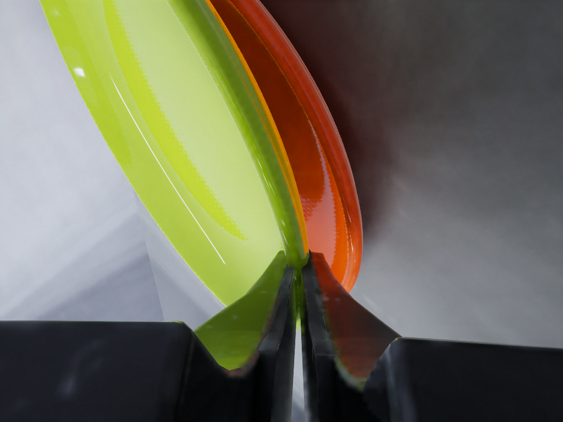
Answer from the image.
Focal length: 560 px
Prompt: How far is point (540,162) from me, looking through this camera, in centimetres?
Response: About 11 centimetres.

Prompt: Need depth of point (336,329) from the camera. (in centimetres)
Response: Approximately 9 centimetres.

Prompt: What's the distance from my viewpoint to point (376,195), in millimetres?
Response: 167 millimetres, roughly.

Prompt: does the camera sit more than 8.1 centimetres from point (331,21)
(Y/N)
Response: Y

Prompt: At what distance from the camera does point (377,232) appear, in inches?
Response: It's 7 inches away.

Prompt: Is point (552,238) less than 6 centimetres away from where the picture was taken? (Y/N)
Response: N

